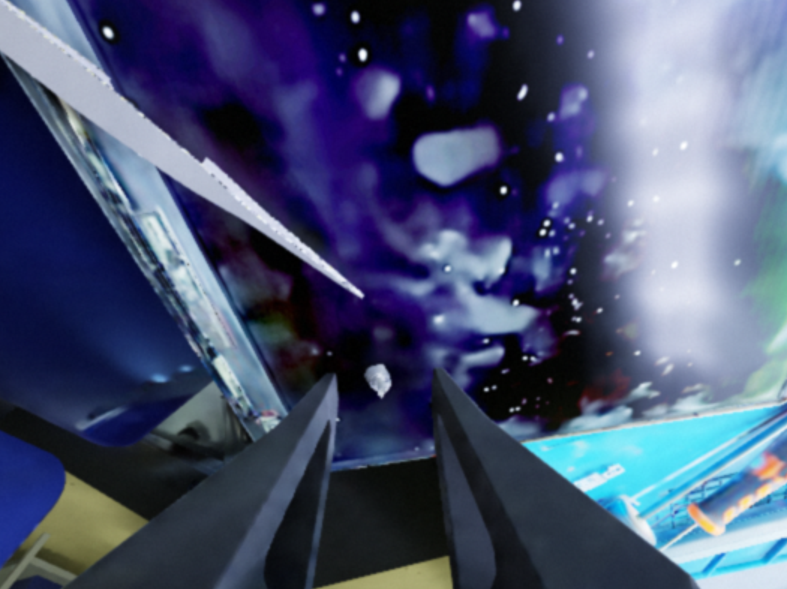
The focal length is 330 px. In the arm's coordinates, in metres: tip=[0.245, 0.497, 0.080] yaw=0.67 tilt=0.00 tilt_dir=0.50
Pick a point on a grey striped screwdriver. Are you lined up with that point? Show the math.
Grey striped screwdriver: at (618, 511)
Spot straight below the gripper: (384, 373)
Gap right in the picture ≈ 0.118 m
Gap up in the picture ≈ -0.092 m
Picture right, in the arm's axes = (cos(yaw), sin(yaw)) = (cos(0.67), sin(0.67)) = (0.784, 0.621)
Picture up, in the arm's axes = (-sin(yaw), cos(yaw)) = (-0.621, 0.784)
Move = gap right · picture right + gap up · picture up = 0.118 · (0.784, 0.621) + (-0.092) · (-0.621, 0.784) = (0.150, 0.001) m
Goal = tip + move = (0.245, 0.497) + (0.150, 0.001) = (0.395, 0.498) m
Length of the move = √(0.150² + 0.001²) = 0.150 m
Lined up (within 0.02 m)? 0.150 ≥ 0.02, so no
